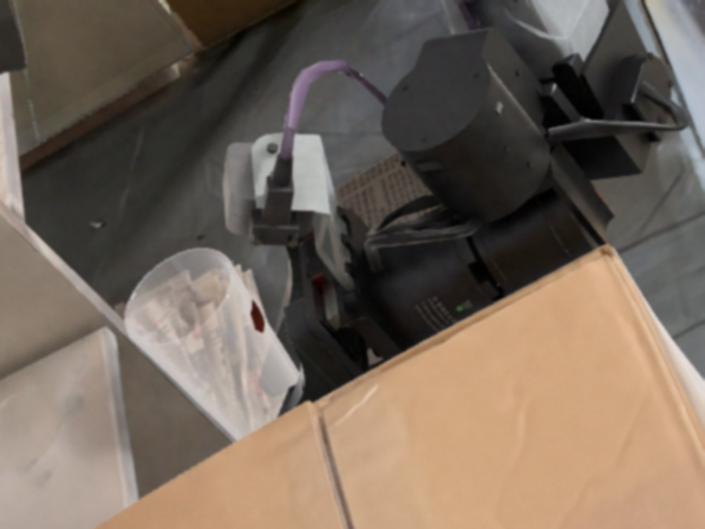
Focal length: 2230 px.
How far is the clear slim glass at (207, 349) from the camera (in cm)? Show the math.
Actual size ~ 5.6 cm
Opposite edges: (175, 382), (254, 303)
Apparent size = sqrt((254 - 175)**2 + (382 - 303)**2) = 112 px
Distance from the camera = focal length * actual size / apparent size = 2230 * 5.6 / 112 = 111.5 cm
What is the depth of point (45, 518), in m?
1.129
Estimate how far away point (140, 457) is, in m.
1.274
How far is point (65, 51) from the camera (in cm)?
156.7
